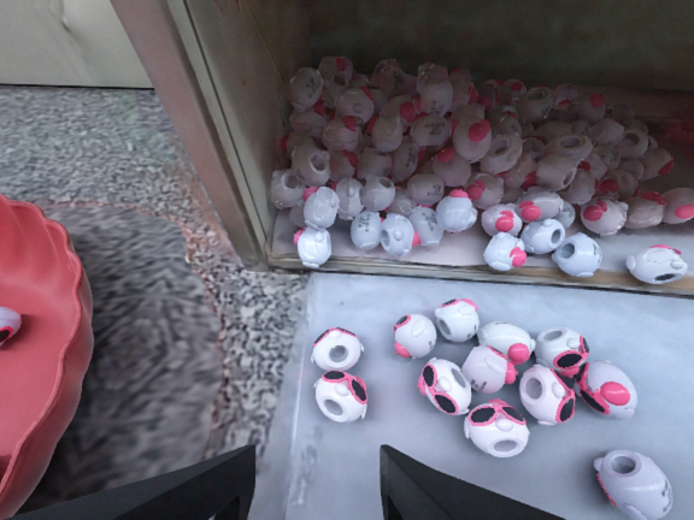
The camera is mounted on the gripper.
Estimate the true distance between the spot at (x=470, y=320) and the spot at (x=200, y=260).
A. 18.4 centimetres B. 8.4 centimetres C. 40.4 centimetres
A
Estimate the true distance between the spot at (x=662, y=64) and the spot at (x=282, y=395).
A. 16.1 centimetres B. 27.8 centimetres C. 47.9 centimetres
C
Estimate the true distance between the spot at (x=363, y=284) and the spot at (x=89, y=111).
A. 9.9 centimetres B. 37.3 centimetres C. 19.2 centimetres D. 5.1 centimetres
B
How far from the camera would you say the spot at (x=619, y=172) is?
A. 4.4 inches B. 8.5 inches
B
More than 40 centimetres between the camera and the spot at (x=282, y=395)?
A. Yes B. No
B
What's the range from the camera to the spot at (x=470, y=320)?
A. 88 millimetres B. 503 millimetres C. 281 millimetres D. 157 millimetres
D
